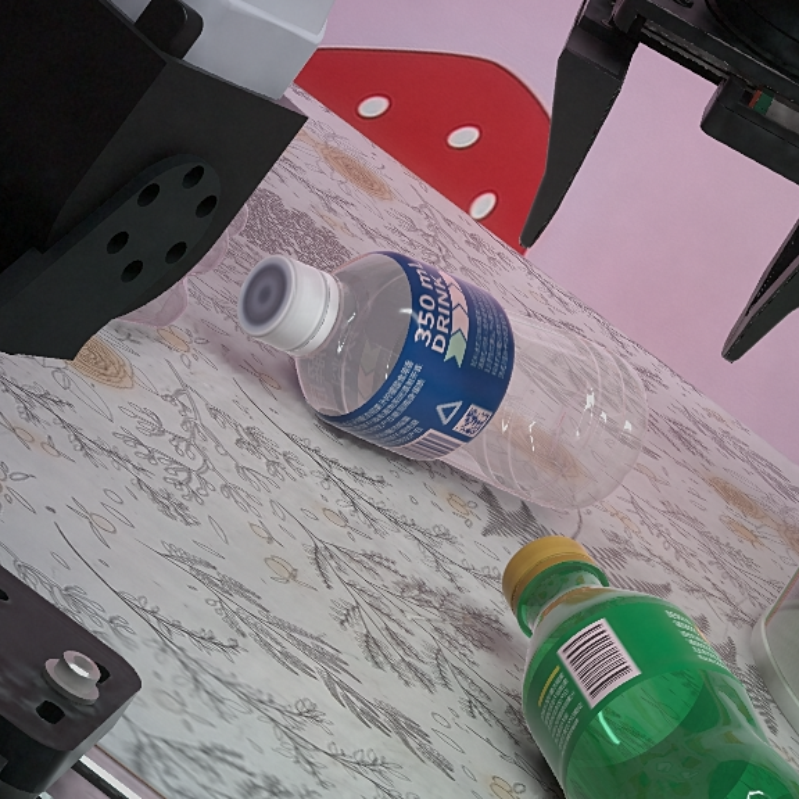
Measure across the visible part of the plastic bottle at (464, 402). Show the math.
True span ≈ 5.7 cm
Endpoints: (440, 460), (504, 309)
Span in pixels = √((504 − 440)² + (460 − 309)²) = 164 px
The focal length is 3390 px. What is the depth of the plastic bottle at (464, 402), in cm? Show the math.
Depth = focal length × true span ÷ span in pixels = 3390 × 5.7 ÷ 164 = 117.8 cm
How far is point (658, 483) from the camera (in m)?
1.359
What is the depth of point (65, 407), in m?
1.031
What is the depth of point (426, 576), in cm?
110.3
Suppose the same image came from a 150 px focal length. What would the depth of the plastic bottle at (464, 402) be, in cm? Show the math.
Depth = focal length × true span ÷ span in pixels = 150 × 5.7 ÷ 164 = 5.2 cm
